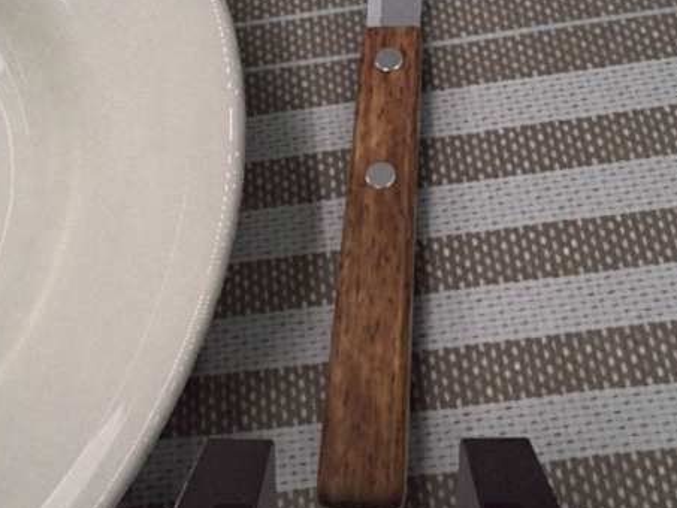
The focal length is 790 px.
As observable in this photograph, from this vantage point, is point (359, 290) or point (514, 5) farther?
point (514, 5)

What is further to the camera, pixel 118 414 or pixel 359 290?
pixel 359 290

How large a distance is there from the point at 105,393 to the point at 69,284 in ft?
0.08

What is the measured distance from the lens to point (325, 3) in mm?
184

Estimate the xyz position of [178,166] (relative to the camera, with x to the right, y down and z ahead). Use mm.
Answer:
(-28, -15, 141)

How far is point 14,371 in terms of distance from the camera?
0.14 meters

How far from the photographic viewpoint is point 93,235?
145 mm

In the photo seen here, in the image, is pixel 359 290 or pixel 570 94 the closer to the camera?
pixel 359 290

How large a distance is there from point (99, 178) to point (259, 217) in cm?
3.3

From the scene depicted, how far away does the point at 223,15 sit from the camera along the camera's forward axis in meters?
0.15

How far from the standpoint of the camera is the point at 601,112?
0.537 feet

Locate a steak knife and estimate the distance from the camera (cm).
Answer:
(383, 162), 15.5 cm

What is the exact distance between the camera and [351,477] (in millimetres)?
133

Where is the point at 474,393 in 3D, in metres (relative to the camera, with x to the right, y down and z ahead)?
(0.025, 0.026, 0.146)

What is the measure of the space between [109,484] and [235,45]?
79 mm

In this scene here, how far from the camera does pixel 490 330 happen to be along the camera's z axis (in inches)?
5.91

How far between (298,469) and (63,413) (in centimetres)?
4.3

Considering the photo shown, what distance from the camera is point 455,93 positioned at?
6.70 inches
